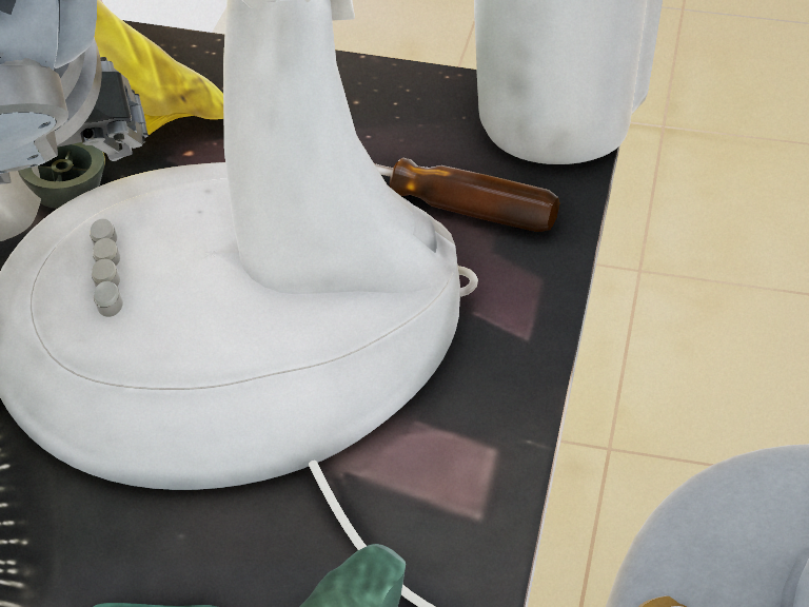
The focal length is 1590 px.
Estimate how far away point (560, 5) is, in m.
0.859
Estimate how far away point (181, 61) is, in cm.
101.3
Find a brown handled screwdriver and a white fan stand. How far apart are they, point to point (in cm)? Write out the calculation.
Brown handled screwdriver: at (496, 207), depth ≈ 88.7 cm
White fan stand: at (136, 305), depth ≈ 78.5 cm
Offset across the image ≈ 19.1 cm
Depth offset = 88.7 - 78.5 = 10.2 cm
Distance = √(offset across the image² + depth offset²) = √(19.1² + 10.2²) = 21.7 cm
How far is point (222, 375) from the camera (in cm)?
76.7
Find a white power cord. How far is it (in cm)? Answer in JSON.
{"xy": [322, 485], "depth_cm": 75.2}
